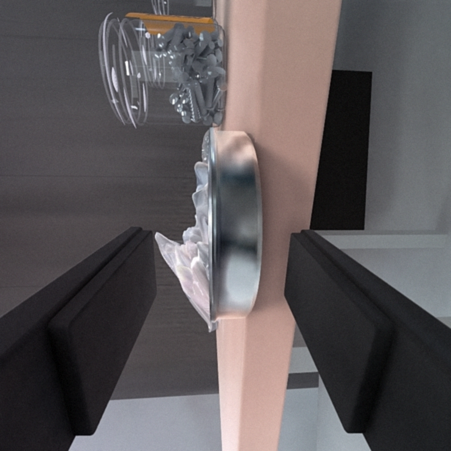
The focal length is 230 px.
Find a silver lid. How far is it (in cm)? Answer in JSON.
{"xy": [242, 181], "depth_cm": 7.0}
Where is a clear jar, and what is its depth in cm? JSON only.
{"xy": [148, 59], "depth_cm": 17.7}
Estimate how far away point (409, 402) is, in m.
0.030
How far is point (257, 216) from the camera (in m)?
0.069
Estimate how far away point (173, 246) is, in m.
0.312
